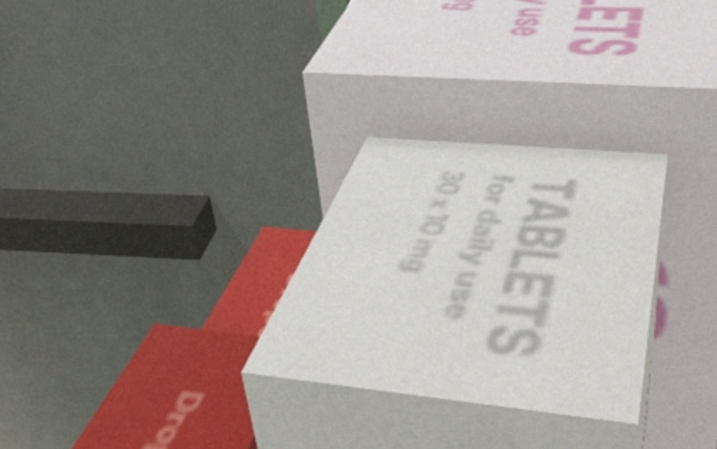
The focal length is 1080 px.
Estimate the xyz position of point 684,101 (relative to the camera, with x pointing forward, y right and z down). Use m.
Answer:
(0.191, 0.058, -0.022)

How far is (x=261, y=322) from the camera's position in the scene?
0.270 meters

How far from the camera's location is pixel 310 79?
0.210 meters

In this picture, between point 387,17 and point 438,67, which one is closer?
point 438,67

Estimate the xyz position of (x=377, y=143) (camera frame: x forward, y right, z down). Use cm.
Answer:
(20.7, 0.4, -1.6)

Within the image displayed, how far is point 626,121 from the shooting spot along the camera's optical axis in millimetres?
197

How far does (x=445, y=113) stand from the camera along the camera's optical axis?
0.677 ft

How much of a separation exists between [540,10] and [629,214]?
0.061 metres

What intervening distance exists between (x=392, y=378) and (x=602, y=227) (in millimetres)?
48

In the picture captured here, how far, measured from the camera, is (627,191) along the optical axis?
0.607ft

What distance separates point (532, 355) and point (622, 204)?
41 mm

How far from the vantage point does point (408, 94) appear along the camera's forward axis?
8.12 inches

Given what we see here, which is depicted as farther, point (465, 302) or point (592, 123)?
point (592, 123)

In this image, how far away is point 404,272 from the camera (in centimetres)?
17.2

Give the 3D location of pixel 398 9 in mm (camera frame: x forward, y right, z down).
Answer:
(230, 9, -46)

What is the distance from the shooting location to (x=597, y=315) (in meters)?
0.159

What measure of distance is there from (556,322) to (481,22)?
83 mm

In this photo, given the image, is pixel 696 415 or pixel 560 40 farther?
pixel 696 415

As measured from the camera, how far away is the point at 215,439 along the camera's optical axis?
204 mm

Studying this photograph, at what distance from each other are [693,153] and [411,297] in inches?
2.56

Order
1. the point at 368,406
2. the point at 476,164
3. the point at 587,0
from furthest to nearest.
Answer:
the point at 587,0 > the point at 476,164 > the point at 368,406

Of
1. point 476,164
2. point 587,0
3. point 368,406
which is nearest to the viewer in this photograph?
point 368,406

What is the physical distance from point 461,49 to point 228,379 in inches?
3.17
